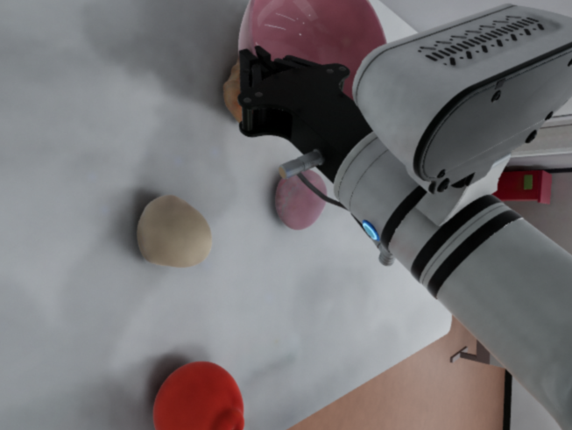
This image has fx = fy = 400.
The camera is separated from the beige lumpy ball at <173, 218> by 31.1 centimeters.
The camera is separated from the spot at pixel <256, 426> by 44.9 centimeters.
The camera is separated from the red round fruit at <191, 422> by 31.0 centimeters.
The camera is separated from the spot at pixel <497, 110> by 13.5 centimeters.
The camera is separated from the spot at pixel <175, 12> by 36.3 centimeters.
